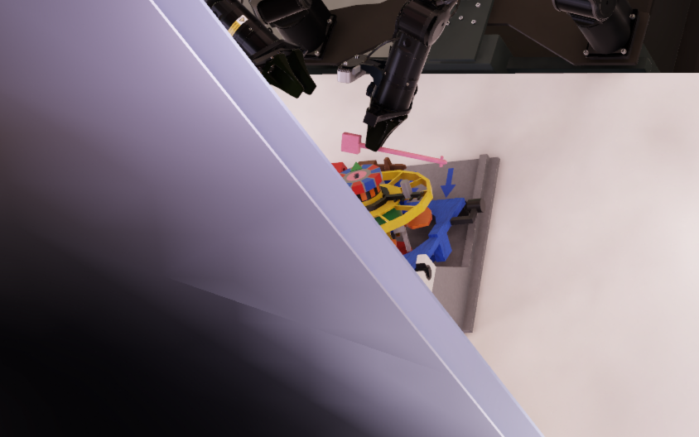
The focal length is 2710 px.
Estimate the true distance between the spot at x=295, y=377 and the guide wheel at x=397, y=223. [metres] 1.30 m
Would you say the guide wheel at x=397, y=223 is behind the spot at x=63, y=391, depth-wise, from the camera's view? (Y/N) Y
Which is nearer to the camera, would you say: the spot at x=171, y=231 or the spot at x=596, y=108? the spot at x=171, y=231
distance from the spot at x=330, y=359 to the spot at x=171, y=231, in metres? 0.28 m
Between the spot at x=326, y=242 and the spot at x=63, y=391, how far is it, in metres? 0.72 m
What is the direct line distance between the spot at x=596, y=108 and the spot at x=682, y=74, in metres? 0.16 m
